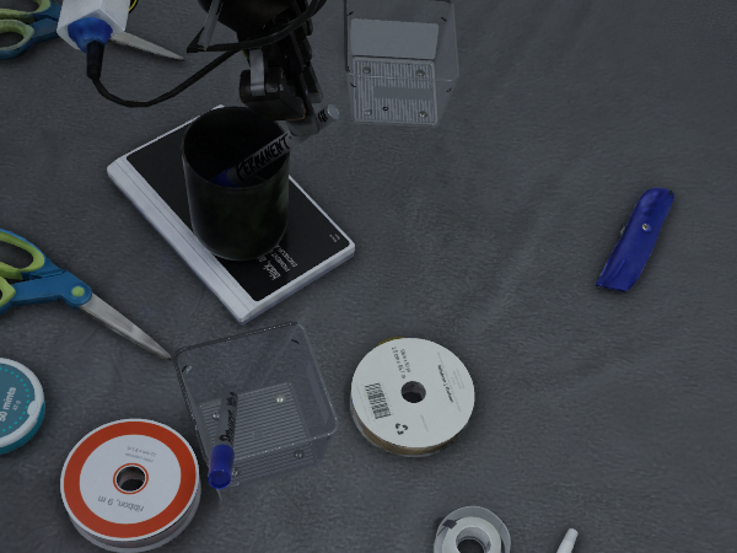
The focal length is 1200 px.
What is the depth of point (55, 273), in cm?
98.3
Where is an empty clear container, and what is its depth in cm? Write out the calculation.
Location: (421, 71)
Edges: (345, 63), (459, 63)
Apparent size = 459 − 345 = 114 px
True size ≈ 10.1 cm
Depth = focal length × true size ÷ apparent size = 1200 × 10.1 ÷ 114 = 106.3 cm
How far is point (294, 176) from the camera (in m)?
1.081
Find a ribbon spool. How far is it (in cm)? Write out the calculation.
Location: (157, 467)
Edges: (60, 486), (201, 486)
Apparent size = 201 − 60 = 141 px
True size ≈ 10.1 cm
Depth = focal length × true size ÷ apparent size = 1200 × 10.1 ÷ 141 = 86.0 cm
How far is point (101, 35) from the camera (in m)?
0.718
